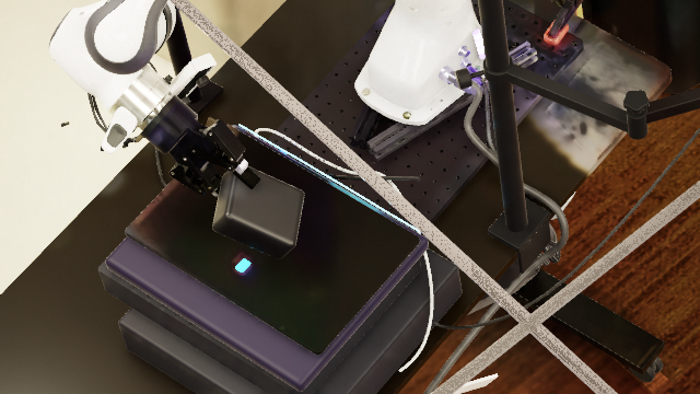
(1) Can I get the width of the rounded rectangular box seen at x=238, y=210 in centimeters? Roughly is fine. Don't use digits.
Solution: Twelve centimetres
